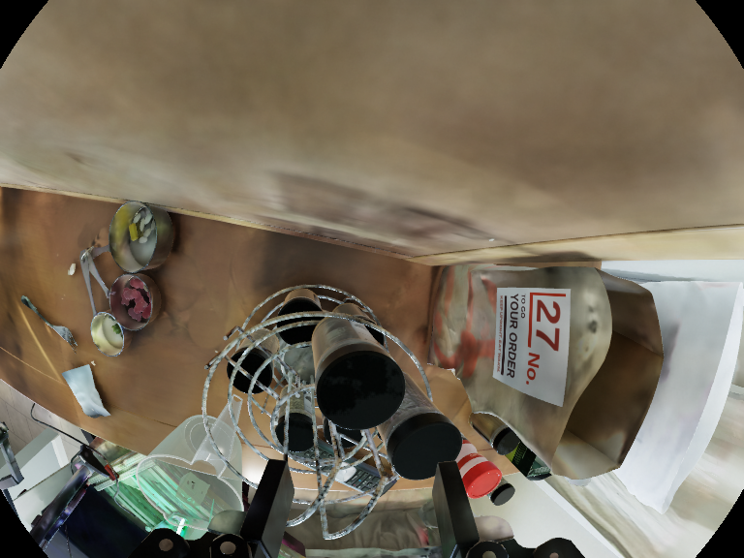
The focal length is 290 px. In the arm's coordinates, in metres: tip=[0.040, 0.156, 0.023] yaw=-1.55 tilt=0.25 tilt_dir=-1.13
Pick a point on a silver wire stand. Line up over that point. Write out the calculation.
Silver wire stand: pixel (294, 358)
Where the gripper would land: (347, 426)
Gap right in the picture ≈ -0.035 m
Gap up in the picture ≈ -0.046 m, after correcting for the viewing angle (in raw pixels, the point is above the landing spot)
Picture right, in the arm's axes = (cos(yaw), sin(yaw)) = (cos(-1.55), sin(-1.55)) = (0.021, -1.000)
Picture up, in the arm's axes = (-sin(yaw), cos(yaw)) = (1.000, 0.021)
Move = gap right × picture right + gap up × picture up = -0.035 × (0.021, -1.000) + (-0.046) × (1.000, 0.021) = (-0.047, 0.034) m
Target = tip + move = (0.040, 0.156) + (-0.047, 0.034) = (-0.007, 0.190) m
Length of the move = √((-0.047)² + 0.034²) = 0.058 m
Lined up before the move (within 0.02 m)? 0.058 ≥ 0.02, so no
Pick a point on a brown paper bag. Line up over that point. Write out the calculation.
Brown paper bag: pixel (543, 357)
Where the gripper would land: (347, 426)
Gap right in the picture ≈ 0.120 m
Gap up in the picture ≈ 0.024 m
Picture right, in the arm's axes = (cos(yaw), sin(yaw)) = (cos(-1.55), sin(-1.55)) = (0.021, -1.000)
Picture up, in the arm's axes = (-sin(yaw), cos(yaw)) = (1.000, 0.021)
Move = gap right × picture right + gap up × picture up = 0.120 × (0.021, -1.000) + 0.024 × (1.000, 0.021) = (0.027, -0.119) m
Target = tip + move = (0.040, 0.156) + (0.027, -0.119) = (0.067, 0.037) m
Length of the move = √(0.027² + (-0.119)²) = 0.122 m
Lined up before the move (within 0.02 m)? 0.122 ≥ 0.02, so no
